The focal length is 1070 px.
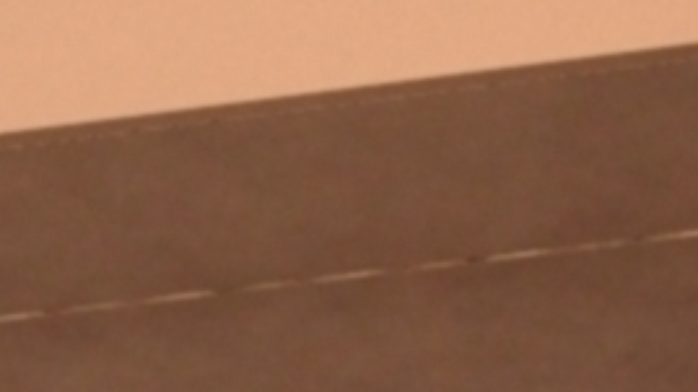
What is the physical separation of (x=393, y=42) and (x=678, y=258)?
20.2 cm

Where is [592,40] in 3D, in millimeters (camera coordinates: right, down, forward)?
(101, -64, 444)

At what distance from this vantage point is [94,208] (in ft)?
1.64

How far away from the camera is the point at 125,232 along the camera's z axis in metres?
0.52

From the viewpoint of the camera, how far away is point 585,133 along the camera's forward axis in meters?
0.47

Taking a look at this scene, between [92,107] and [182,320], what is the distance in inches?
6.03

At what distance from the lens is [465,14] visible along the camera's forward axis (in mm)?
464

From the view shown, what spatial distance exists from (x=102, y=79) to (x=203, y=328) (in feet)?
0.54

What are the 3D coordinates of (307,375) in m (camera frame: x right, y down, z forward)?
(-0.024, 0.106, 0.625)

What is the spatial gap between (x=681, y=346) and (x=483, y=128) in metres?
0.24

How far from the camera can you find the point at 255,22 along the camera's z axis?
1.575 ft

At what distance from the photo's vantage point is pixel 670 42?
43.6 centimetres

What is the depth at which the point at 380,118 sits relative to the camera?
1.514 ft

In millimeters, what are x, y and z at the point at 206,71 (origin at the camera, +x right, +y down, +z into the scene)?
(-60, -52, 465)

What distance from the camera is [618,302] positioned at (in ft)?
1.90

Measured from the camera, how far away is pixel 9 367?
0.60 metres
